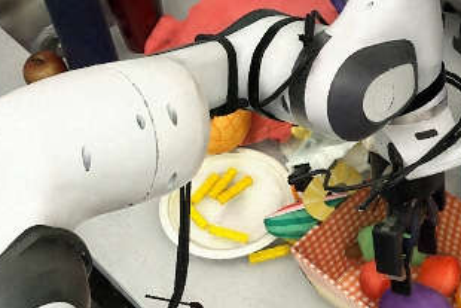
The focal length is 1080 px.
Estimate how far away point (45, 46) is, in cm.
187.5
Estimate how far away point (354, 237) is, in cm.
128.9
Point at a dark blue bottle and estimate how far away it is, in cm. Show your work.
Position in the image: (72, 18)
Endpoints: (52, 24), (102, 8)
Span in pixels = sqrt((102 - 52)^2 + (24 - 8)^2) = 52 px
Actual span ≈ 7.2 cm
Depth = focal length * actual span / span in pixels = 1080 * 7.2 / 52 = 149.5 cm
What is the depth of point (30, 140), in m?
0.731
